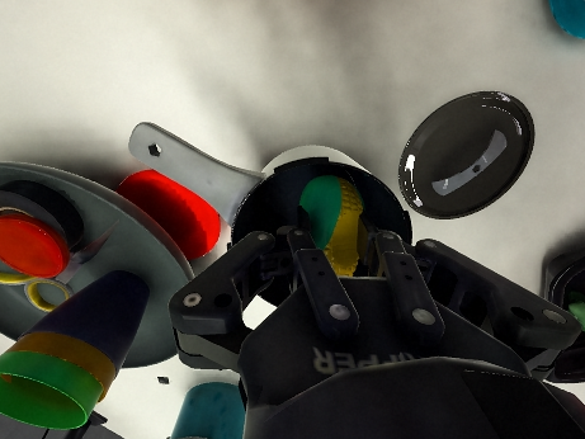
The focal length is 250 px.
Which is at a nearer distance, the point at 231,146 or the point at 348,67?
the point at 348,67

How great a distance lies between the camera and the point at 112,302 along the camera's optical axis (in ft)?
0.707

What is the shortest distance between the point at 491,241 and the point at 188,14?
1.123ft

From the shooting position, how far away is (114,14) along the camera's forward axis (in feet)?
0.537

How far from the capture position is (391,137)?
0.212 meters

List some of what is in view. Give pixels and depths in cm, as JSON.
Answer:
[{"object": "black pot lid", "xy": [444, 170], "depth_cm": 21.7}, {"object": "orange-brown cup", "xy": [97, 362], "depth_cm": 18.3}, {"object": "scissors", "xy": [88, 251], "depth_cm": 24.0}, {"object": "green cup", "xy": [37, 400], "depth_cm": 19.7}, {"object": "dark blue cup", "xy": [109, 322], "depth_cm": 20.3}]

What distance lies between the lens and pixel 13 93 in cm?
18.4

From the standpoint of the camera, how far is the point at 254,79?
7.33 inches

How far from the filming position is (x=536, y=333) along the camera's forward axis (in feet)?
0.265

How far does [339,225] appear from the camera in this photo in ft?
0.496

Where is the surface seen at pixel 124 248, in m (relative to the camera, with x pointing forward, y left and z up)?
(0.239, 0.163, -0.027)

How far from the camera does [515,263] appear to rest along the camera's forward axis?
286mm

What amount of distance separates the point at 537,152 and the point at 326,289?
0.261m

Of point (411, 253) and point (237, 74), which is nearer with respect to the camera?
point (411, 253)

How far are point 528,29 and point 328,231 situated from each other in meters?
0.207

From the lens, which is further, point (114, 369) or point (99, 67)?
point (114, 369)

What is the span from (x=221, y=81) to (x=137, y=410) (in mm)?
524

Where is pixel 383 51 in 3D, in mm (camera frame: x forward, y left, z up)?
(181, -66, 123)
